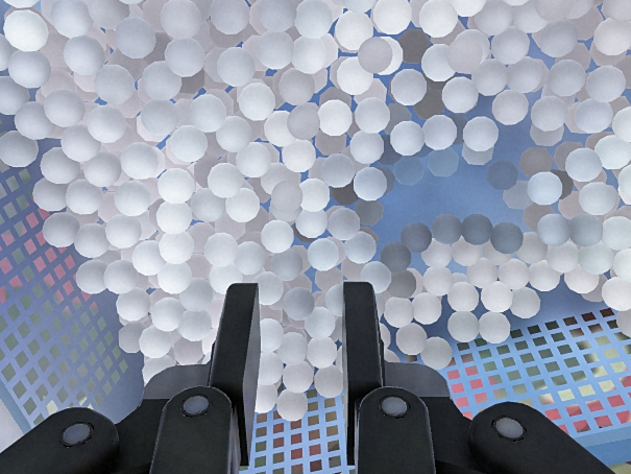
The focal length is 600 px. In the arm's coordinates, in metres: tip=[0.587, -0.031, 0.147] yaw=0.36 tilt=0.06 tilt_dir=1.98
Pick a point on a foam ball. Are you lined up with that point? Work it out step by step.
Foam ball: pixel (301, 120)
Spot straight below the gripper: (306, 231)
Error right in the picture ≈ -0.002 m
Error up in the picture ≈ 0.038 m
Picture right, in the arm's axes = (cos(yaw), sin(yaw)) = (cos(0.36), sin(0.36)) = (0.936, 0.352)
Picture up, in the arm's axes = (-sin(yaw), cos(yaw)) = (-0.352, 0.936)
Move = error right * picture right + error up * picture up = -0.002 * (0.936, 0.352) + 0.038 * (-0.352, 0.936) = (-0.015, 0.035) m
Goal = tip + move = (0.587, -0.031) + (-0.015, 0.035) = (0.572, 0.004) m
Distance to move = sqrt((-0.015)^2 + 0.035^2) = 0.038 m
Lined up (within 0.02 m)? 0.038 >= 0.02, so no
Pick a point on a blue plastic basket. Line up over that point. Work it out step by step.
Blue plastic basket: pixel (128, 398)
Spot straight below the gripper: (306, 231)
Error right in the picture ≈ -0.065 m
Error up in the picture ≈ -0.065 m
Picture right, in the arm's axes = (cos(yaw), sin(yaw)) = (cos(0.36), sin(0.36)) = (0.936, 0.352)
Picture up, in the arm's axes = (-sin(yaw), cos(yaw)) = (-0.352, 0.936)
Move = error right * picture right + error up * picture up = -0.065 * (0.936, 0.352) + (-0.065) * (-0.352, 0.936) = (-0.038, -0.084) m
Goal = tip + move = (0.587, -0.031) + (-0.038, -0.084) = (0.549, -0.115) m
Distance to move = sqrt((-0.038)^2 + (-0.084)^2) = 0.092 m
Lined up to begin with (within 0.02 m)? 0.092 >= 0.02, so no
